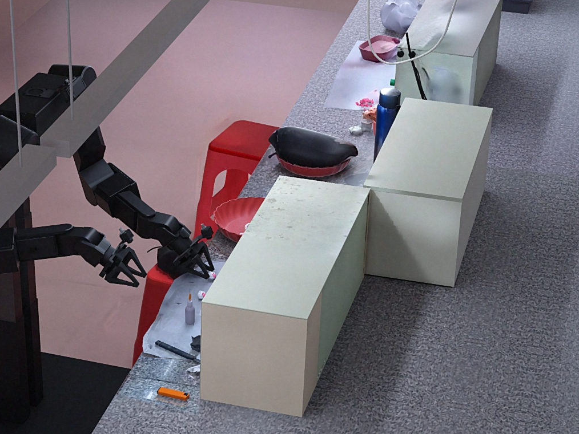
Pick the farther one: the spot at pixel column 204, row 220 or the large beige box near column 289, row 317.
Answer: The spot at pixel column 204, row 220
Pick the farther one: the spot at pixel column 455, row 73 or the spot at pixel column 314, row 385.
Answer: The spot at pixel column 455, row 73
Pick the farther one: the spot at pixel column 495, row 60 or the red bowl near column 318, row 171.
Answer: The spot at pixel column 495, row 60
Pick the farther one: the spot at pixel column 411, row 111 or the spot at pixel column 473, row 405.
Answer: The spot at pixel column 411, row 111
